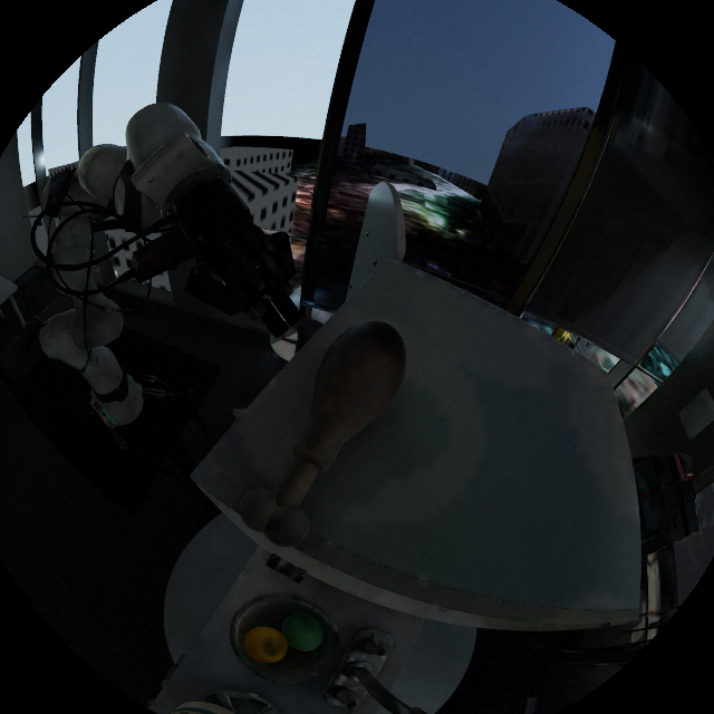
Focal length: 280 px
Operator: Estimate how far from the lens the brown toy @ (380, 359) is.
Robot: 11.5 cm.
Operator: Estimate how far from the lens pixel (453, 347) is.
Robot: 19.1 cm.
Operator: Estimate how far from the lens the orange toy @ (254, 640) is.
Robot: 23.8 cm.
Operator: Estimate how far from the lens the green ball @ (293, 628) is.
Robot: 27.2 cm.
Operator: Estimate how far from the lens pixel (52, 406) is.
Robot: 60.4 cm.
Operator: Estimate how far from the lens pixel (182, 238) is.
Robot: 27.2 cm.
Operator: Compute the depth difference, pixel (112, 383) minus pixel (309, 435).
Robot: 45.7 cm.
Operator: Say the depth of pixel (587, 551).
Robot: 9.4 cm.
